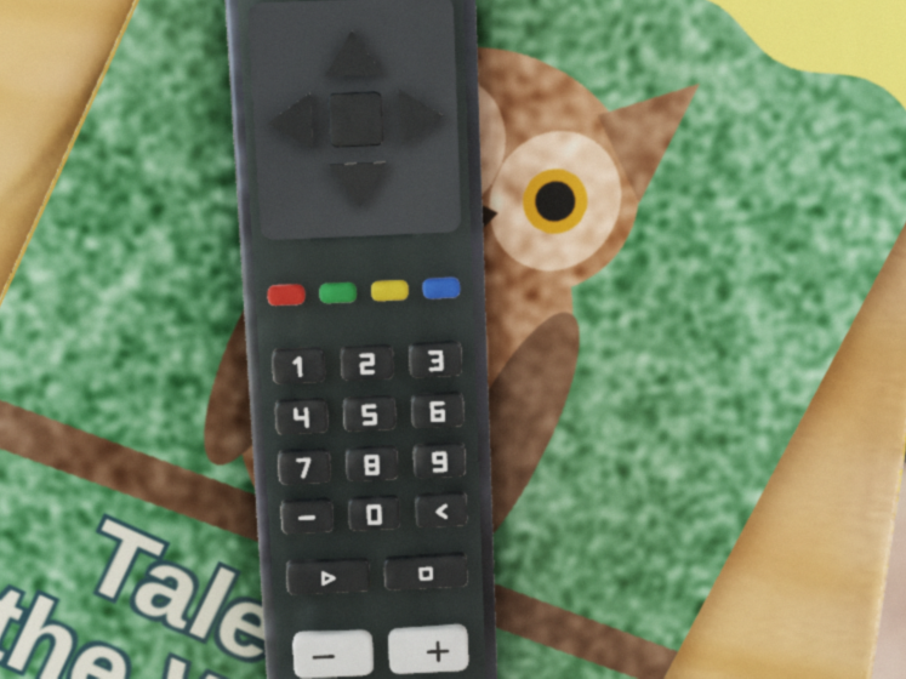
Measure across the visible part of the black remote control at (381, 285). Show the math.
Physical size: about 3.7 cm
Endpoints: (242, 290), (484, 282)
Size in the image = sqrt((484 - 242)^2 + (290 - 282)^2) = 242 px
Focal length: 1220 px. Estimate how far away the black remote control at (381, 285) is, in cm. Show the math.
Distance = focal length * physical size / size in the image = 1220 * 3.7 / 242 = 18.7 cm
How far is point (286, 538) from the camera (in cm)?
19.0
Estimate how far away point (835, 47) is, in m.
0.197
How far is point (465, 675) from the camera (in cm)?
19.4
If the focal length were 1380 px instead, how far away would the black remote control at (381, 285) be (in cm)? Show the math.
Distance = focal length * physical size / size in the image = 1380 * 3.7 / 242 = 21.1 cm
